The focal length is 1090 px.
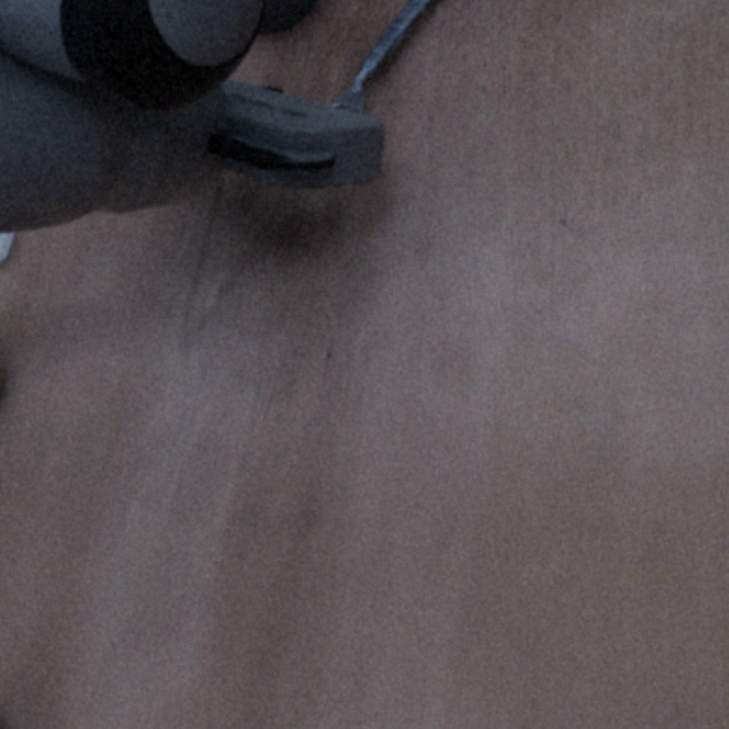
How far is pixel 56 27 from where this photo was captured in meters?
0.451

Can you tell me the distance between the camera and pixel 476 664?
52.5 cm

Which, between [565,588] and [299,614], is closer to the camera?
[565,588]

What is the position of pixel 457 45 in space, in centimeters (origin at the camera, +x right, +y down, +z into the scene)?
(6.3, -21.7, 73.6)

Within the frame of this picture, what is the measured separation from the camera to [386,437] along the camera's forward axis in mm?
604

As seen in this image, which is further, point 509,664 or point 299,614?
point 299,614

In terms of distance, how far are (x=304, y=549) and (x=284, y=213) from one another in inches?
9.31

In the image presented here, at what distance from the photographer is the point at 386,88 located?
739mm

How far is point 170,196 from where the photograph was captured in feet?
1.960

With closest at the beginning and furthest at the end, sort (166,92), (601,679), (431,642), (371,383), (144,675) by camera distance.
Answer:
(166,92) → (601,679) → (431,642) → (144,675) → (371,383)

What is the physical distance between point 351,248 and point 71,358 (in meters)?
0.200

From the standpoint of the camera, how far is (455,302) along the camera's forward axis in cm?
63.2

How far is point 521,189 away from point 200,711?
1.139 ft

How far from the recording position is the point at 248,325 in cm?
67.8

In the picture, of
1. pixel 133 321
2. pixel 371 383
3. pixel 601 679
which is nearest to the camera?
pixel 601 679

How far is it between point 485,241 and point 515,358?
3.34 inches

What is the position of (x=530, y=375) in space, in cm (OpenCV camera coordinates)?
(9.0, 0.6, 59.1)

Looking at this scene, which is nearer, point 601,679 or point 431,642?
point 601,679

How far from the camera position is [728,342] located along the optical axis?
1.839 feet

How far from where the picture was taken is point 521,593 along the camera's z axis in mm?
534

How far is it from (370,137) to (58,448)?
27.4 cm

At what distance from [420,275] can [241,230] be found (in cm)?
13.9

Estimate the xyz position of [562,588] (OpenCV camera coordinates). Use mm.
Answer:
(95, 107, 528)
